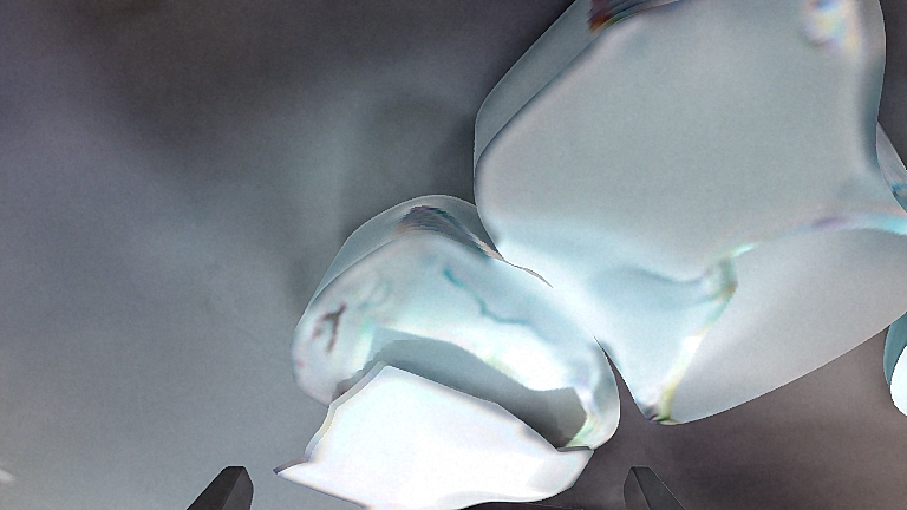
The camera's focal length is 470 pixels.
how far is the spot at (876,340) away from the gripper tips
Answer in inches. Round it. 4 inches
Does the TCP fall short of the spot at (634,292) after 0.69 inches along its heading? No
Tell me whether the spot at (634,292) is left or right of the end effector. Right
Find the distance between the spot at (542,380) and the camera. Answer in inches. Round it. 4 inches
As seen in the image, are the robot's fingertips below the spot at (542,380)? Yes
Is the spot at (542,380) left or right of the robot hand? Right
